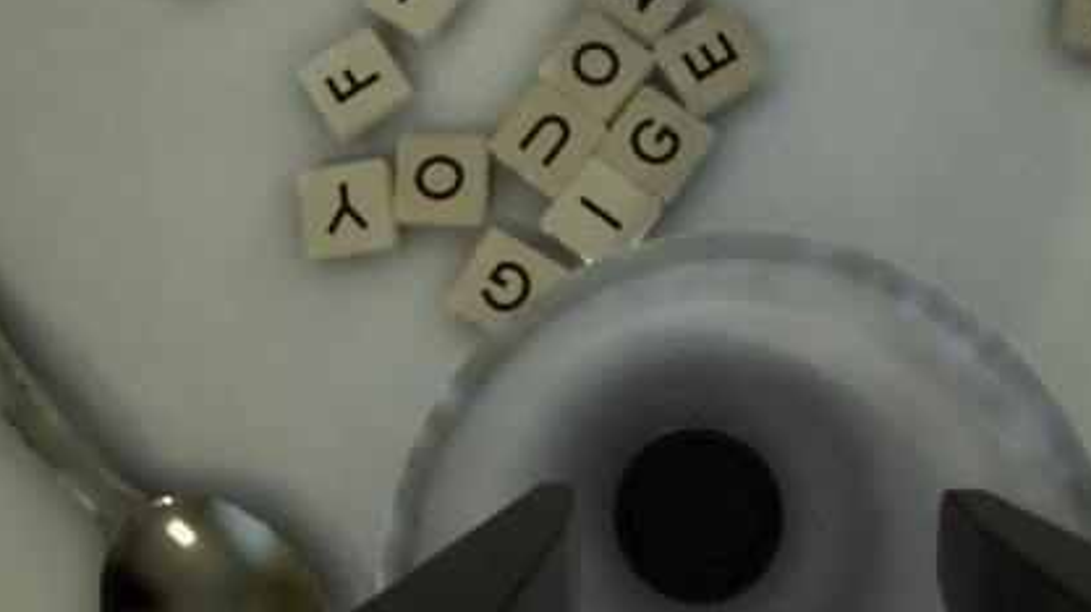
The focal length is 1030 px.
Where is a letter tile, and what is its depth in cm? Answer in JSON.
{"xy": [453, 168], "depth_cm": 22.1}
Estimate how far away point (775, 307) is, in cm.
15.7
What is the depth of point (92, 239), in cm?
22.6
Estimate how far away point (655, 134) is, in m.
0.221
